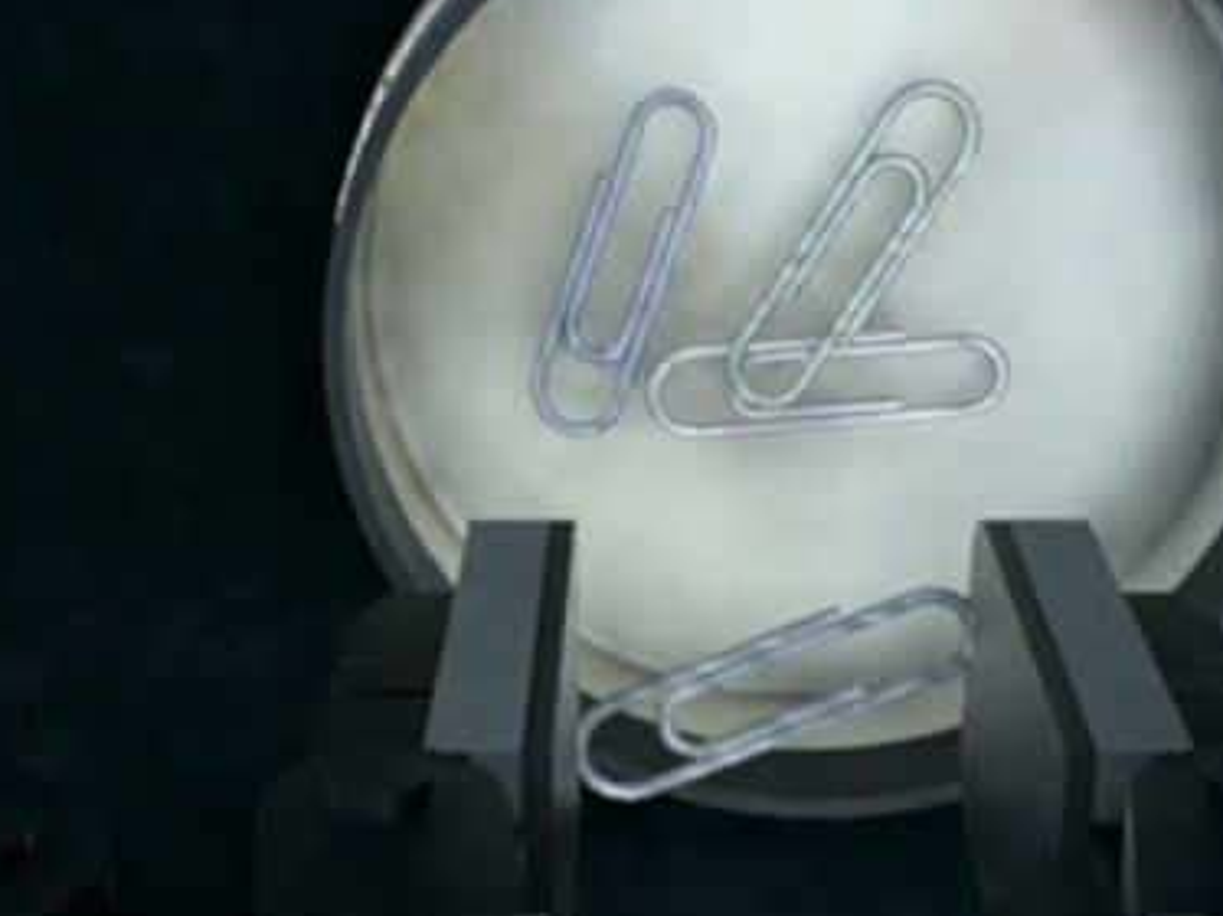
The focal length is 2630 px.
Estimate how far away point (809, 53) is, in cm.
19.7
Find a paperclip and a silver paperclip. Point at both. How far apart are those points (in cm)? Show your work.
Paperclip: at (842, 325), depth ~ 20.0 cm
Silver paperclip: at (763, 734), depth ~ 17.2 cm
Gap in the image plane ~ 3.0 cm
Depth gap = 20.0 - 17.2 = 2.8 cm
Straight-line distance = sqrt(gap in the image plane**2 + depth gap**2) = sqrt(3.0**2 + 2.8**2) = 4.1 cm
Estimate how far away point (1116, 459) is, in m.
0.21
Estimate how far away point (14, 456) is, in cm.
20.8
